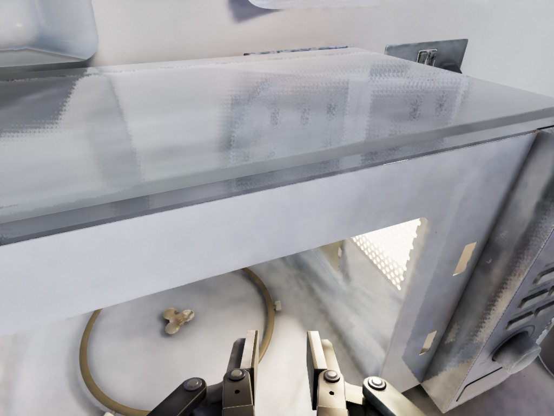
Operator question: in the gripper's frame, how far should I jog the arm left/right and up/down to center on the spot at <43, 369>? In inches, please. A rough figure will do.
left by 8; down by 3
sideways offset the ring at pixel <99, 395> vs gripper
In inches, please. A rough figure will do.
left by 6
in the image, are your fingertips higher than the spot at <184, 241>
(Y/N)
N
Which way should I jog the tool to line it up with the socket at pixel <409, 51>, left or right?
right
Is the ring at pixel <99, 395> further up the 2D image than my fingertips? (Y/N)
N
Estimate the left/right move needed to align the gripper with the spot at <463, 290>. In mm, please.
right by 125
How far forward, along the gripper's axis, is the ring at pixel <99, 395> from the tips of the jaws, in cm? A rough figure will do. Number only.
5
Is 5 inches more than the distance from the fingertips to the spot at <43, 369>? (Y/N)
N
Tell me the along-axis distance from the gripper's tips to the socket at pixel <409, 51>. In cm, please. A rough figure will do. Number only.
29
